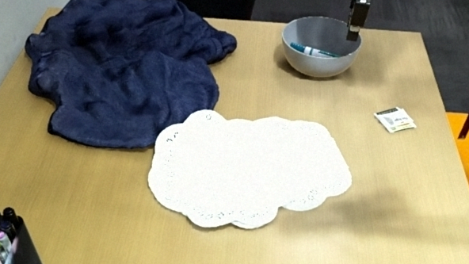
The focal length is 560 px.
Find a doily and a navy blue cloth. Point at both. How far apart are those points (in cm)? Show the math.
Doily: pixel (261, 163), depth ≈ 99.5 cm
Navy blue cloth: pixel (155, 60), depth ≈ 106.1 cm
Difference in the image plane ≈ 28.4 cm
Depth difference = 106.1 − 99.5 = 6.6 cm
Distance = √(difference in the image plane² + depth difference²) = √(28.4² + 6.6²) = 29.2 cm
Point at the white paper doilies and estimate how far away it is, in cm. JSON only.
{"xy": [276, 135], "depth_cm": 105.7}
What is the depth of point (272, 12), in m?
2.89
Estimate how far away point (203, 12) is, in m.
1.70
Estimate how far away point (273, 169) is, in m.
0.98
